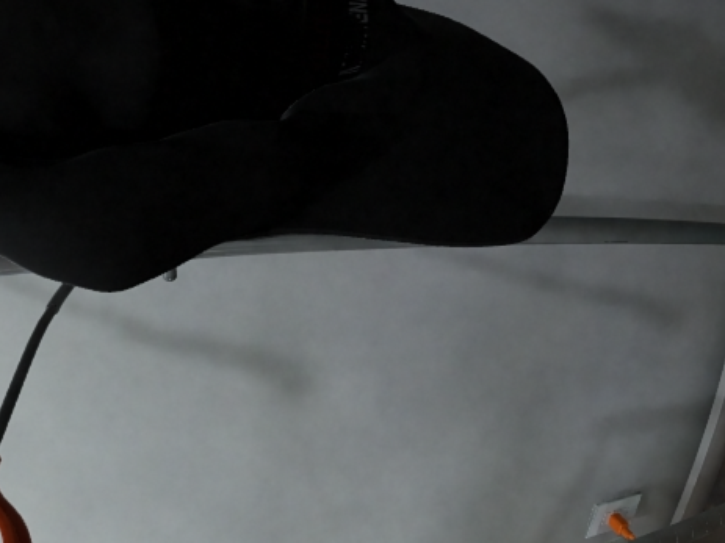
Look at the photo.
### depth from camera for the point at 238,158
About 0.137 metres

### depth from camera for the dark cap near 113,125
About 0.136 metres

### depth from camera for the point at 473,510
About 0.789 metres

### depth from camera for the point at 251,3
About 0.145 metres

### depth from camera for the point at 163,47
About 0.130 metres

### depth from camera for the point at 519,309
About 0.713 metres

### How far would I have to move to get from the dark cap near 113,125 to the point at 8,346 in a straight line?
About 0.541 metres

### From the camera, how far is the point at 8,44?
About 0.108 metres

